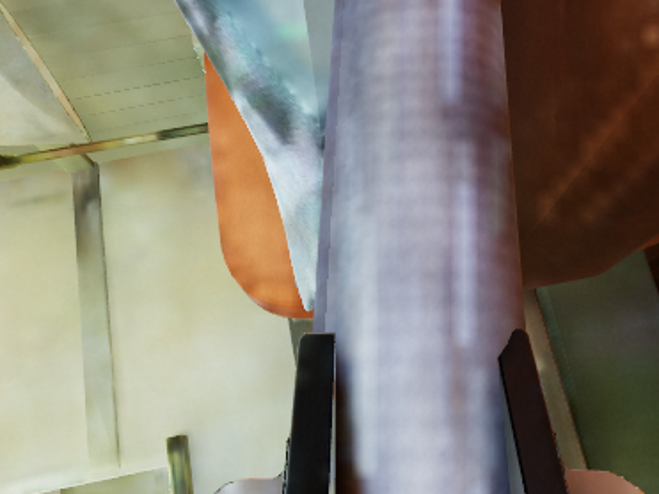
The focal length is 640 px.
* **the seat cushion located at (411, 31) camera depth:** 14cm
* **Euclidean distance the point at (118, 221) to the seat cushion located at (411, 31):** 177cm
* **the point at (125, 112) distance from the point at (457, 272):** 163cm
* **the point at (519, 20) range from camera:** 30cm
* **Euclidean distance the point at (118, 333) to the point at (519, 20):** 158cm
